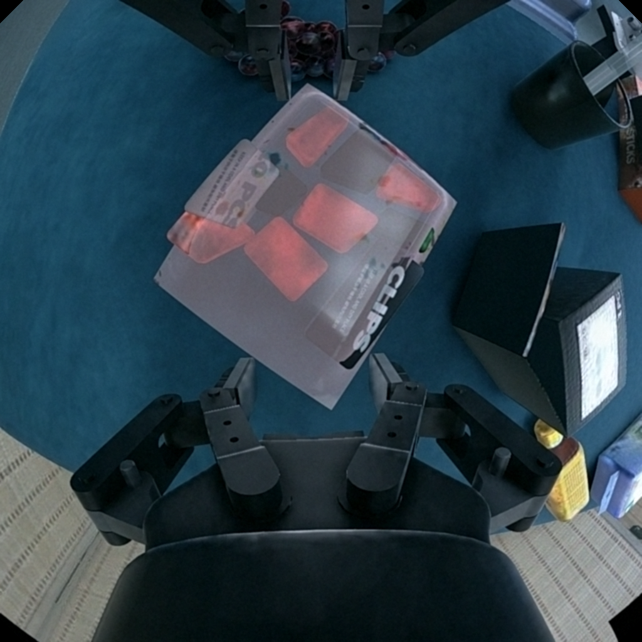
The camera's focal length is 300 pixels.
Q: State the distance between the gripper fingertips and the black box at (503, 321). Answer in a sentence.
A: The black box at (503, 321) is 12.7 centimeters away.
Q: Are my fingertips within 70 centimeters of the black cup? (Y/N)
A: Y
